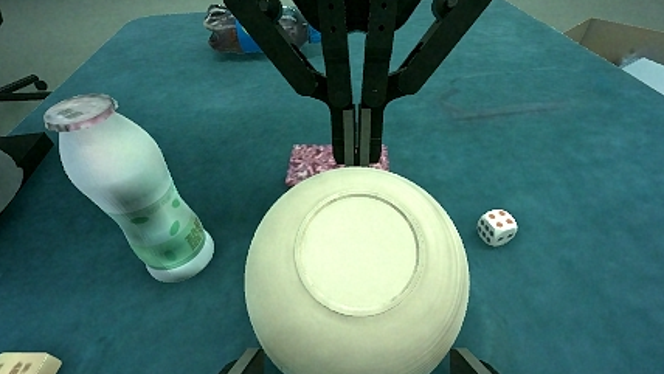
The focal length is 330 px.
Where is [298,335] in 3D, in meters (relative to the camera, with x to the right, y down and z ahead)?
(-0.012, 0.055, 0.119)

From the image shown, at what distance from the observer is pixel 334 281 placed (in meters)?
0.119

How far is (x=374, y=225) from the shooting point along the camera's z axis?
0.128 metres

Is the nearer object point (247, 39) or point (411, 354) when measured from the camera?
point (411, 354)

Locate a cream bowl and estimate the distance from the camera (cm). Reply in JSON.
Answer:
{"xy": [366, 247], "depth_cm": 12.4}

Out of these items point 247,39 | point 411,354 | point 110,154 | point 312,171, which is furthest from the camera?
point 247,39

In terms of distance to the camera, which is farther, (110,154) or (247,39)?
(247,39)

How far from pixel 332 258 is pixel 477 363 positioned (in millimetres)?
72

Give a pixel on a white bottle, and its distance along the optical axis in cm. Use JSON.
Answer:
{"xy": [121, 169], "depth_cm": 14.9}

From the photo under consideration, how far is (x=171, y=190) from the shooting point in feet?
0.586

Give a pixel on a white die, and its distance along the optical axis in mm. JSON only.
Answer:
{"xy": [501, 230], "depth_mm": 199}

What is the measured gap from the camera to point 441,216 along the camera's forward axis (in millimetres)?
139

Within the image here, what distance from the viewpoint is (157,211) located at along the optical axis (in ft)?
0.568

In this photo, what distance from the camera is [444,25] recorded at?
0.502 ft

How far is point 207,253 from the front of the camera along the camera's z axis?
0.699 feet

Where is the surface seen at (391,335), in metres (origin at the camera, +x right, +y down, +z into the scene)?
(0.022, 0.054, 0.114)

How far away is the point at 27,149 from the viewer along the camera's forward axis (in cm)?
29.4

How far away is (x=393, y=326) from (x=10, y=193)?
0.302 m

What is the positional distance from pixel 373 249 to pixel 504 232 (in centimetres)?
12.0
